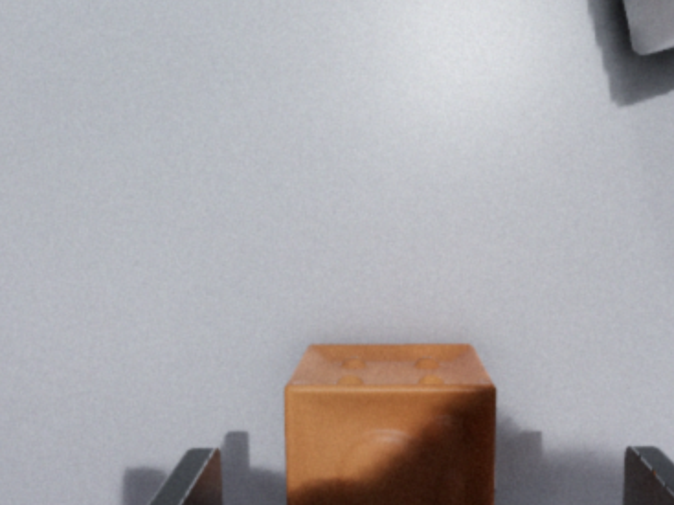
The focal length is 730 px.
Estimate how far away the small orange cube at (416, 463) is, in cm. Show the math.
Real size ≈ 5.4 cm
Endpoints: (284, 463), (495, 463)
Size in pixels = 495 − 284 = 211 px
Distance = focal length × real size ÷ size in pixels = 730 × 5.4 ÷ 211 = 18.7 cm
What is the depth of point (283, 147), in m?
0.228
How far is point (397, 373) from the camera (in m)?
0.210
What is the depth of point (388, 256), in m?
0.232
